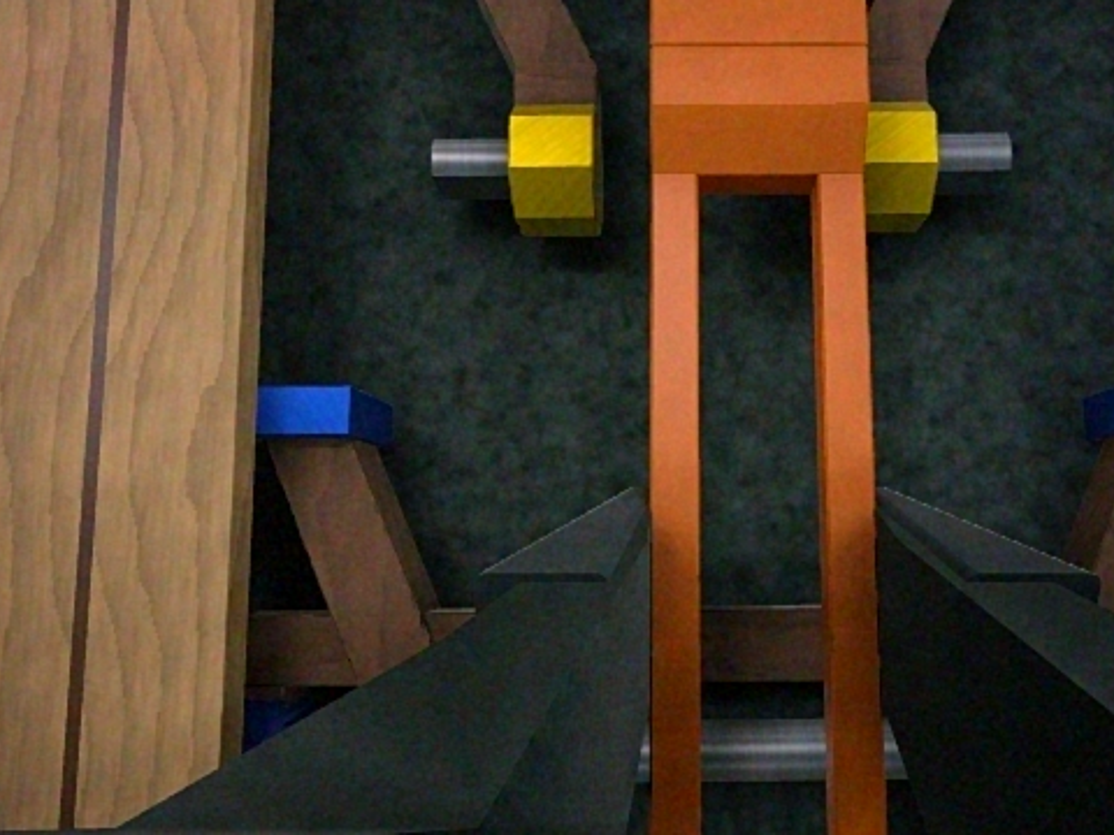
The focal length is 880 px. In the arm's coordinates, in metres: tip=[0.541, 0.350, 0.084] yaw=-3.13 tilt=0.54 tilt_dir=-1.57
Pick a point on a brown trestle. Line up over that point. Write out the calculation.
Brown trestle: pixel (546, 61)
Going straight down, the gripper lands at: (742, 553)
Offset right in the picture ≈ -0.025 m
Offset up in the picture ≈ 0.062 m
Picture right, in the arm's axes = (cos(yaw), sin(yaw)) = (cos(-3.13), sin(-3.13)) = (-1.000, -0.012)
Picture up, in the arm's axes = (-sin(yaw), cos(yaw)) = (0.012, -1.000)
Move = offset right × picture right + offset up × picture up = -0.025 × (-1.000, -0.012) + 0.062 × (0.012, -1.000) = (0.026, -0.062) m
Target = tip + move = (0.541, 0.350) + (0.026, -0.062) = (0.567, 0.288) m
Distance to move = √(0.026² + (-0.062)²) = 0.067 m
Lined up already (within 0.02 m)? 0.067 ≥ 0.02, so no
